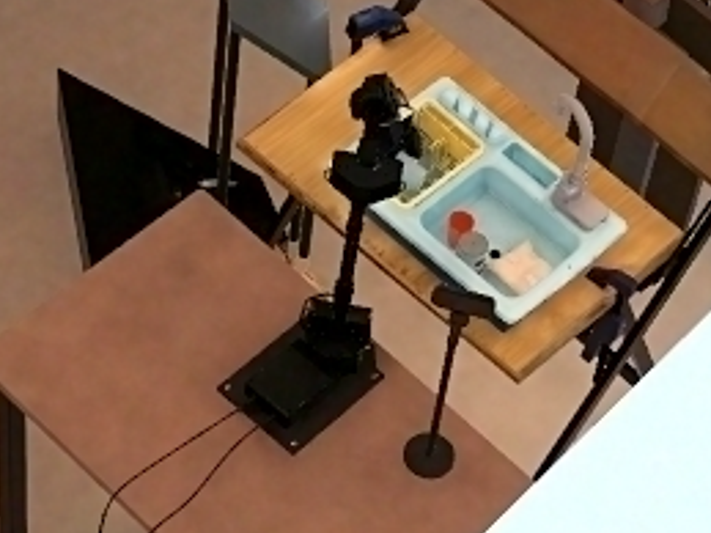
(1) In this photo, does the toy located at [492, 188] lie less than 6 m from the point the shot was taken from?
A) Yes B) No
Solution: A
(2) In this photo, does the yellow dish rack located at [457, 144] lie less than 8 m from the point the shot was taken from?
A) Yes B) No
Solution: A
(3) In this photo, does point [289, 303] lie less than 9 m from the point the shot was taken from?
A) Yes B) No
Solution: A
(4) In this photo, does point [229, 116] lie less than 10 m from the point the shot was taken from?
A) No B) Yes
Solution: B
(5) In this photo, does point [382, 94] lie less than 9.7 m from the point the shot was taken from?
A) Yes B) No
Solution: A
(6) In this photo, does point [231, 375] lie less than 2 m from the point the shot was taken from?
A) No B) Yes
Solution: A
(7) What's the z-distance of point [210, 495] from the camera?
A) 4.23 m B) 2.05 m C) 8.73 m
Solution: A
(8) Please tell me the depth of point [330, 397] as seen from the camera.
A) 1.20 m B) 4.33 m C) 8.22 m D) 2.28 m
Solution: B
